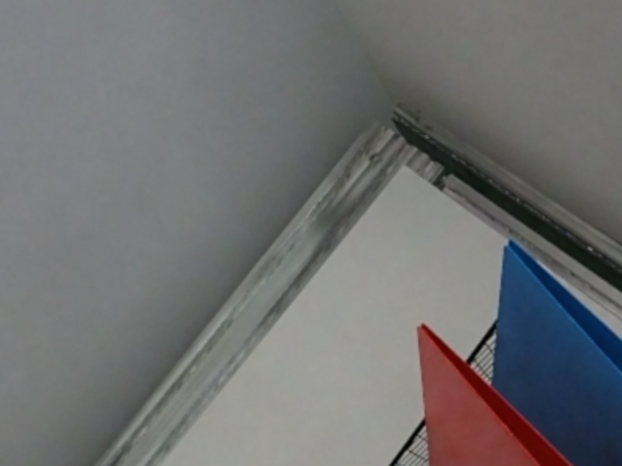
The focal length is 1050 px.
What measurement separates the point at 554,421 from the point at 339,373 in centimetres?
30.5

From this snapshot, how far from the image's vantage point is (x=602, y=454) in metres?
0.602

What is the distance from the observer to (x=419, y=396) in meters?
0.895

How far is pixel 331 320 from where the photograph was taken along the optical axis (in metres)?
0.943

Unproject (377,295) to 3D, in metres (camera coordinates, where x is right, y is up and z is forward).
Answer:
(0.059, -0.056, 0.937)

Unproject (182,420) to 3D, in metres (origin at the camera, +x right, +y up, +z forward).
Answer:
(-0.119, -0.175, 0.992)

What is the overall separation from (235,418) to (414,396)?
6.45 inches

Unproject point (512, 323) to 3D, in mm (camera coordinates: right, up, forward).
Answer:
(119, -54, 616)

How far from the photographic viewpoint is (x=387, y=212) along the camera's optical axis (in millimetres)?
960

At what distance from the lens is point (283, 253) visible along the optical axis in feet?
3.337

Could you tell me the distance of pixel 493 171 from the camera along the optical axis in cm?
98.4

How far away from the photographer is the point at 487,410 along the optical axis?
53.1cm

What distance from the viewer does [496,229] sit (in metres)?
0.944

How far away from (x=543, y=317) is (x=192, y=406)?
500mm

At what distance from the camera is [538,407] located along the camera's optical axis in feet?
2.168

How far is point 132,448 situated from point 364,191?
1.059 ft
